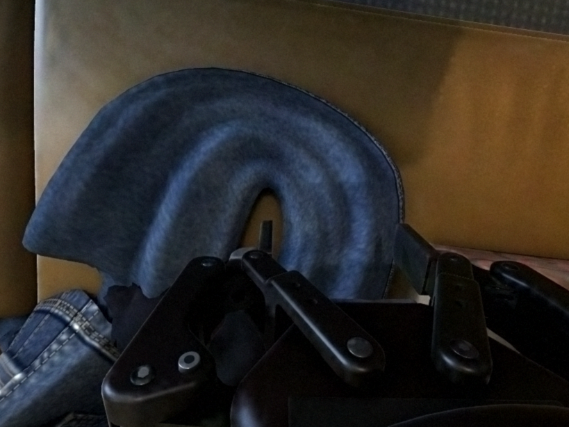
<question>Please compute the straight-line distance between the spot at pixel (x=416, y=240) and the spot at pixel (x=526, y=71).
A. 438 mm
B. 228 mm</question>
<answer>B</answer>
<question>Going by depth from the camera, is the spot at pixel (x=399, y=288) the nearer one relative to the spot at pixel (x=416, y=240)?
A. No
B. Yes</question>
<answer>A</answer>
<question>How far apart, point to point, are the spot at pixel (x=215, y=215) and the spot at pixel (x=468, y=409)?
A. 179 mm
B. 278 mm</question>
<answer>A</answer>
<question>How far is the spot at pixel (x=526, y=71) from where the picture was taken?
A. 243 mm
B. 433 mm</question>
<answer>A</answer>
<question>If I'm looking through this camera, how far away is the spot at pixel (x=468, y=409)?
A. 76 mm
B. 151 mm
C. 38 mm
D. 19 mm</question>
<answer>C</answer>
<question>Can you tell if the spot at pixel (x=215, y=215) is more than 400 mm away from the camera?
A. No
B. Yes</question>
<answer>A</answer>
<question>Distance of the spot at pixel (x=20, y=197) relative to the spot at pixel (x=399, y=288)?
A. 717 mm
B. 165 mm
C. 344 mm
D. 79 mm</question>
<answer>C</answer>
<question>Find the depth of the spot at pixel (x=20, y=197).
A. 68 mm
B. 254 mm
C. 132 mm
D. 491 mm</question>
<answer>B</answer>
